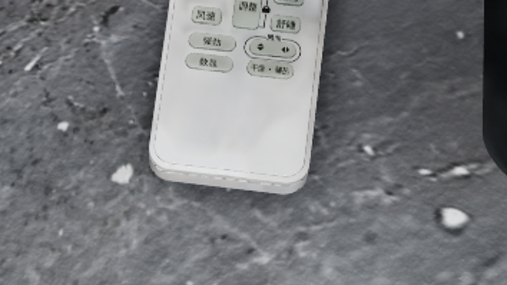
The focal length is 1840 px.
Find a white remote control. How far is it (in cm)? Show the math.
Position in the image: (204, 115)
Opposite edges: (159, 75), (317, 94)
Apparent size = √((317 - 159)² + (94 - 75)²) = 159 px
True size ≈ 5.4 cm
Distance = focal length × true size / apparent size = 1840 × 5.4 / 159 = 62.5 cm
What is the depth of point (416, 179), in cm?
62.6
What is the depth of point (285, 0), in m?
0.629
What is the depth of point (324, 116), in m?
0.635
